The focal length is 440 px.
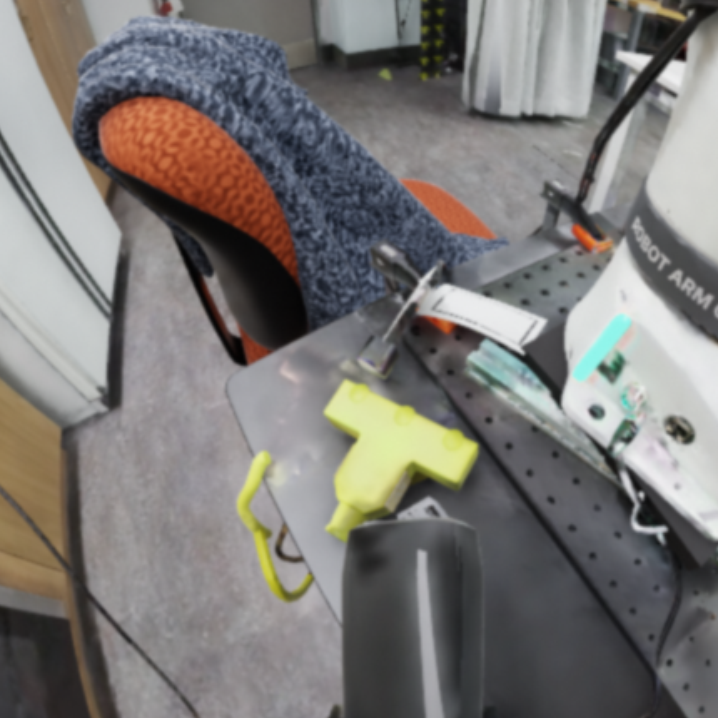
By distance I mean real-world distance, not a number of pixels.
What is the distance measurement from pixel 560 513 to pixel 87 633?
4.207 feet

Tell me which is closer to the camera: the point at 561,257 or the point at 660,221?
the point at 660,221

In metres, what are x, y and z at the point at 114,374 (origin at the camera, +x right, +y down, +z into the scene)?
(-0.861, 0.030, 1.395)

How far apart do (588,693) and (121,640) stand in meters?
1.173

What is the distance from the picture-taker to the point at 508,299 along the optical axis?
15.08 inches

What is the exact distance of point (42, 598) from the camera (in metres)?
0.740

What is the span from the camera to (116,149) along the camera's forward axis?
0.324 metres

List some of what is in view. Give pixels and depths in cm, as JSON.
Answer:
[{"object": "yellow power outlet block", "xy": [363, 483], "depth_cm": 28.2}, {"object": "yellow cord", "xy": [303, 591], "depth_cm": 41.2}, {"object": "orange chair", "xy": [167, 176], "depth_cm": 32.8}]

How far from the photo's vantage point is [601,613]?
23.3 cm

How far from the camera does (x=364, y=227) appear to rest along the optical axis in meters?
0.565

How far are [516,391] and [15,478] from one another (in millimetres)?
1161

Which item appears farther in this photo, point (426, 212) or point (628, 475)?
point (426, 212)

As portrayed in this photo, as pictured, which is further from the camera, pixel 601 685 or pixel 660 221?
pixel 601 685

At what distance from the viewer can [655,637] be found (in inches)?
8.08

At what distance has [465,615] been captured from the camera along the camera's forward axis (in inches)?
4.47

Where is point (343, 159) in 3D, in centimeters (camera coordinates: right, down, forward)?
(-2.4, -23.7, 49.0)

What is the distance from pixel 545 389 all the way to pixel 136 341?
1.504 meters

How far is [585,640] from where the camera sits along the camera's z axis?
22.5cm
